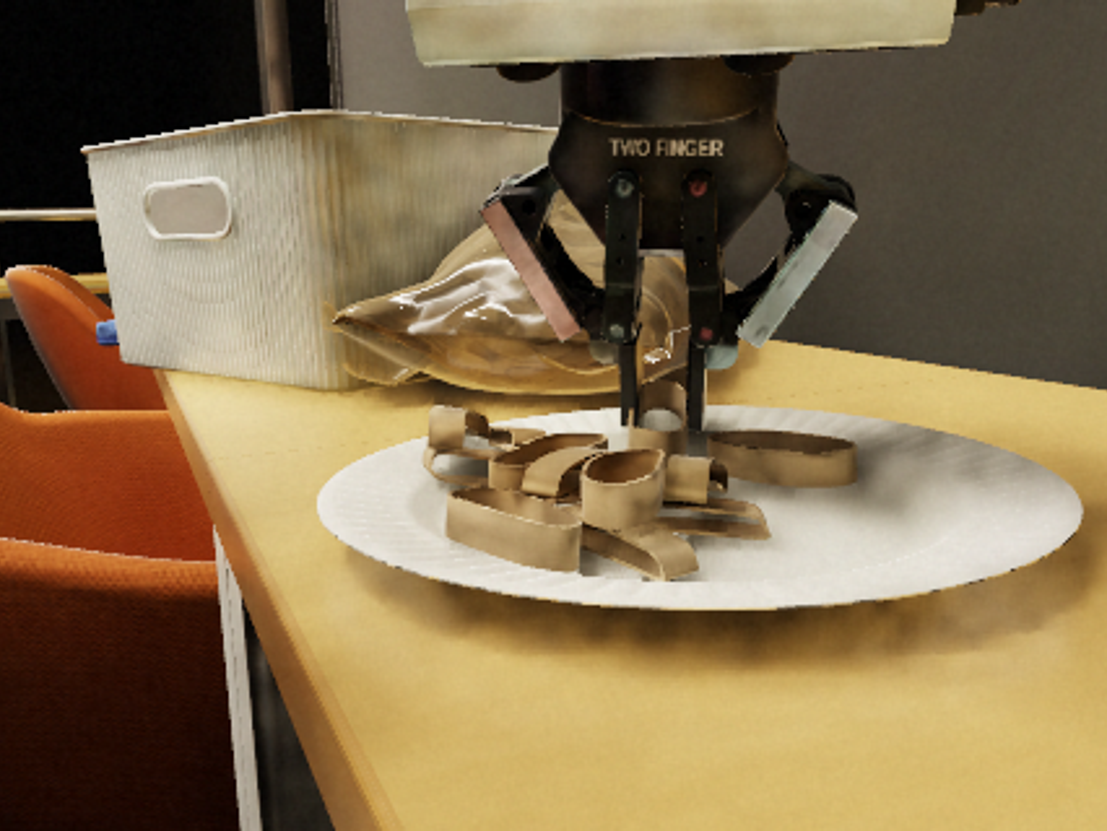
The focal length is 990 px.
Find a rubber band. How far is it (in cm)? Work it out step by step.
Location: (749, 458)
Edge pixels: (706, 450), (857, 465)
Span in the image = √((857 − 706)² + (465 − 450)²) = 152 px
Real span ≈ 5.5 cm
Distance = focal length × real span / span in the image = 990 × 5.5 / 152 = 35.8 cm
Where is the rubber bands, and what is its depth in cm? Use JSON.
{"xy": [497, 525], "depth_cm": 27.1}
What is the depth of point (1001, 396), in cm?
52.7
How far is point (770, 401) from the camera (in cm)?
53.2
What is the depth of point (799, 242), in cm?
34.8
